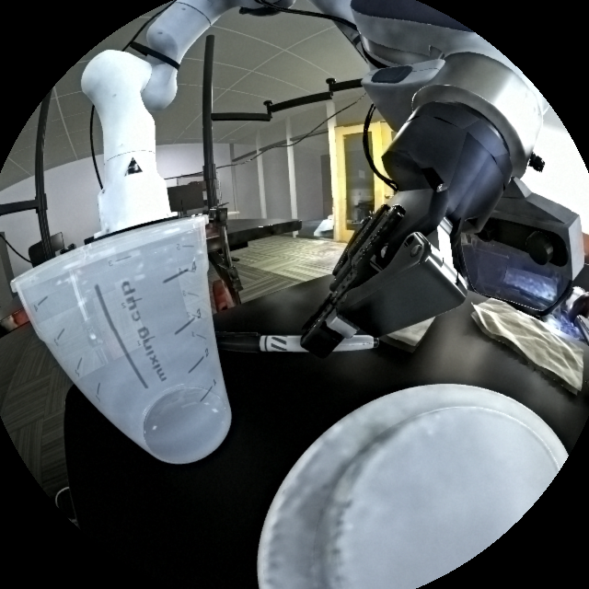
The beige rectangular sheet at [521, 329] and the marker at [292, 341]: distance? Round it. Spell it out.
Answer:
Twenty-five centimetres.
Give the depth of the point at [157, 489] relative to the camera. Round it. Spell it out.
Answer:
Seven centimetres.
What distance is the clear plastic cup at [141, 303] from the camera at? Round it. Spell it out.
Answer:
Five centimetres.
